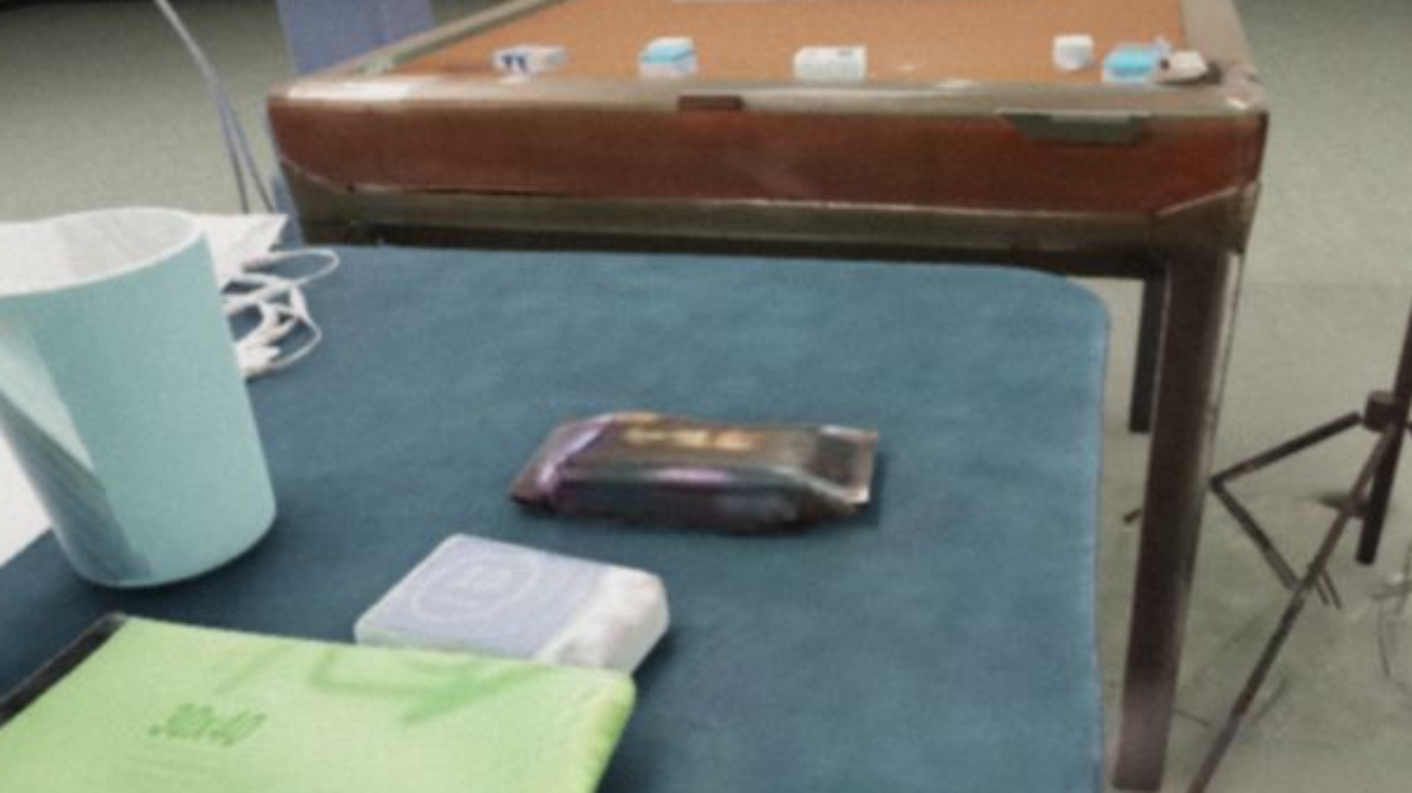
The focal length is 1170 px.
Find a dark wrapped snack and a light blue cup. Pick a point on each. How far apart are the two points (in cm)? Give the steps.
Dark wrapped snack: at (671, 452), depth ≈ 39.9 cm
Light blue cup: at (142, 311), depth ≈ 33.4 cm
Difference across the image ≈ 14.9 cm
Depth difference = 39.9 − 33.4 = 6.5 cm
Distance = √(difference across the image² + depth difference²) = √(14.9² + 6.5²) = 16.3 cm
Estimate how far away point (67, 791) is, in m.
0.260
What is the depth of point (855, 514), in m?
0.393
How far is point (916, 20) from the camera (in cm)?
139.1
